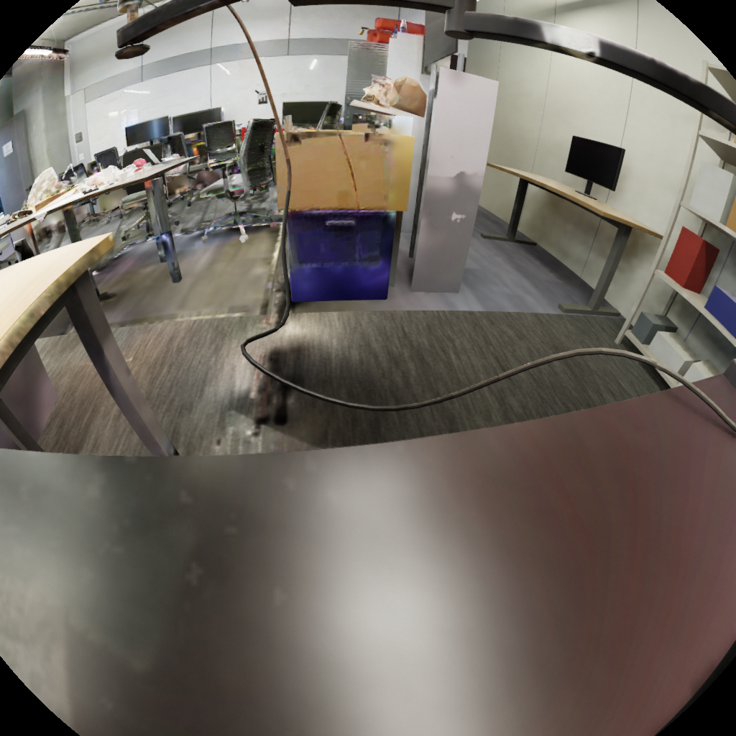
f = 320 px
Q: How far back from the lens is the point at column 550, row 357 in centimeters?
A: It's about 18.6 cm away.
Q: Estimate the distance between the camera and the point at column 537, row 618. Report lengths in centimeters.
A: Approximately 6.6 cm.
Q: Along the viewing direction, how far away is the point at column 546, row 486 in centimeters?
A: Roughly 10.1 cm.
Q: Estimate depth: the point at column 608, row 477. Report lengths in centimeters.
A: I'd say 10.3 cm.
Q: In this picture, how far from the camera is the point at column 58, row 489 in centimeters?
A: Roughly 7.9 cm from the viewpoint.
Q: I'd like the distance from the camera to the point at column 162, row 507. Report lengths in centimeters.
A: Estimated at 8.6 cm.
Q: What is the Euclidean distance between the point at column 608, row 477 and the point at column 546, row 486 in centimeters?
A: That's roughly 3.4 cm.
